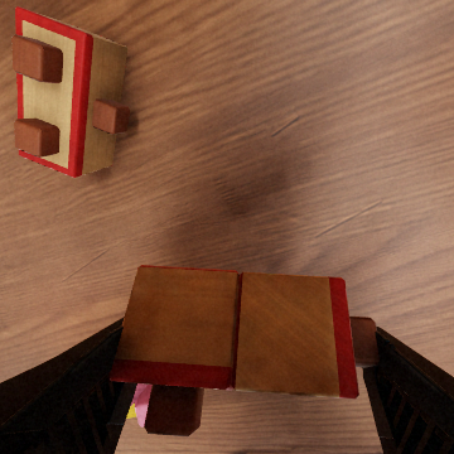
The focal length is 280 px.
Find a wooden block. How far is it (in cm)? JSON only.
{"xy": [285, 329], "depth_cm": 7.6}
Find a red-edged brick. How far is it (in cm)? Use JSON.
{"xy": [52, 86], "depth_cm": 12.2}
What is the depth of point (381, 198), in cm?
14.8
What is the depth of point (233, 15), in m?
0.13
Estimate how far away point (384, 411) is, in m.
0.08
